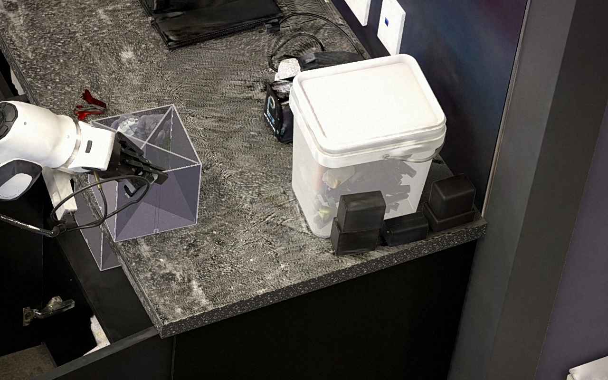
Tell me the distance from the viewpoint to the black cable connector at (270, 27).
[A] 429 centimetres
[B] 1252 centimetres
[C] 733 centimetres
[D] 2140 centimetres
[A] 429 centimetres

Would the surface at (472, 283) be more than 860 centimetres from the camera in this shot?
[A] No
[B] Yes
[A] No

Give me the range from the camera to the surface at (400, 278).
[A] 407 centimetres
[B] 194 centimetres
[C] 93 centimetres
[A] 407 centimetres

please estimate depth for the surface at (78, 288)
[A] 468 centimetres
[B] 765 centimetres
[A] 468 centimetres

Could you estimate how far the surface at (231, 4) is from the camera?
[A] 238 centimetres
[B] 435 centimetres
[B] 435 centimetres

I'd like to know the distance between the black cable connector at (270, 27) and the surface at (400, 278).
[A] 123 centimetres
[B] 56 centimetres
[B] 56 centimetres

